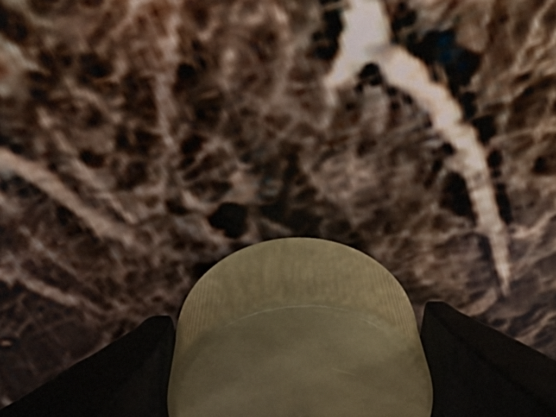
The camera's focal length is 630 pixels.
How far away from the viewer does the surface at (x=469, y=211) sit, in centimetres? 9.7 cm
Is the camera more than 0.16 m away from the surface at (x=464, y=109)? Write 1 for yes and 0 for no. 0
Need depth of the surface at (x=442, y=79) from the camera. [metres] 0.087 m
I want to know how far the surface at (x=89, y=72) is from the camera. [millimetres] 87 mm
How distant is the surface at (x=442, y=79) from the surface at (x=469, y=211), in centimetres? 2.2 cm
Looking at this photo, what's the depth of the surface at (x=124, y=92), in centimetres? 8.8 cm
